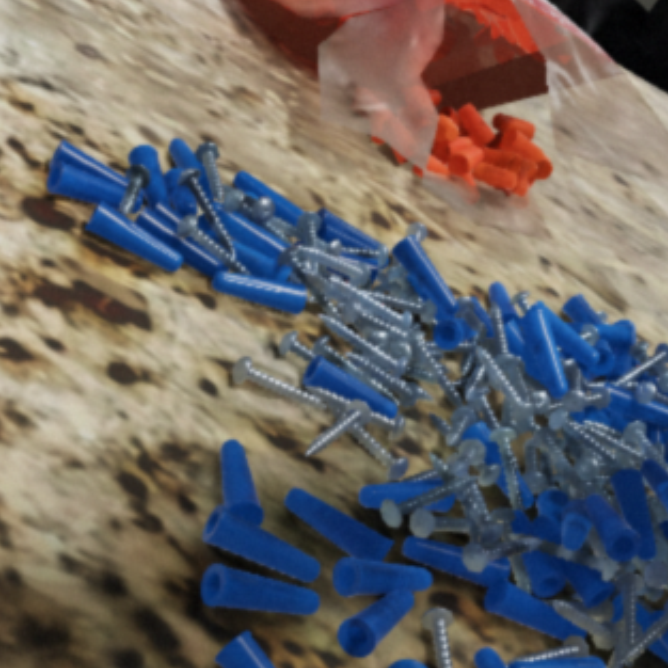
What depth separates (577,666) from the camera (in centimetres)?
33.2

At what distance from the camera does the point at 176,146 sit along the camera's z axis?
0.448 meters

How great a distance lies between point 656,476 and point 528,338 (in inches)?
2.39

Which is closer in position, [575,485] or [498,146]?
[575,485]

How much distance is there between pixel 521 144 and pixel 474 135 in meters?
0.024

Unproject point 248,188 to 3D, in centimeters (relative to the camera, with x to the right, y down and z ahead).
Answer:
(-2.8, -4.7, 45.5)

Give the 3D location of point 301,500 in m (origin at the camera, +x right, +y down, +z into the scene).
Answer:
(-0.008, 0.040, 0.331)

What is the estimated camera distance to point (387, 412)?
0.388 metres

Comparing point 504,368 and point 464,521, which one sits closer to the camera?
point 464,521

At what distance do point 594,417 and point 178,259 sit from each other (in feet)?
0.481

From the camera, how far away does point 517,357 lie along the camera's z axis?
44.0 cm

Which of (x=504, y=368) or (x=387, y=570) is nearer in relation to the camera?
(x=387, y=570)

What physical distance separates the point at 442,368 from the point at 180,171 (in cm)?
10.0

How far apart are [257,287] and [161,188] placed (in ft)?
0.145

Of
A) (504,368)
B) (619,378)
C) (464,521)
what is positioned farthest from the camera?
(619,378)

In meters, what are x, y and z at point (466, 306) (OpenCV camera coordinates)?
(0.042, -0.009, 0.445)

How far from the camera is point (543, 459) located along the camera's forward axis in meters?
0.416

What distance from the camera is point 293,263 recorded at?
41.2cm

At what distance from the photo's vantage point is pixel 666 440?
462 mm

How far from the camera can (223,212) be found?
1.365 ft

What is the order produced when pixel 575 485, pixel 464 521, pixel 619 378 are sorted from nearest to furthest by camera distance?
pixel 464 521
pixel 575 485
pixel 619 378

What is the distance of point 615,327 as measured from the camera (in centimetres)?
49.8

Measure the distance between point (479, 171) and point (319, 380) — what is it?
208 mm
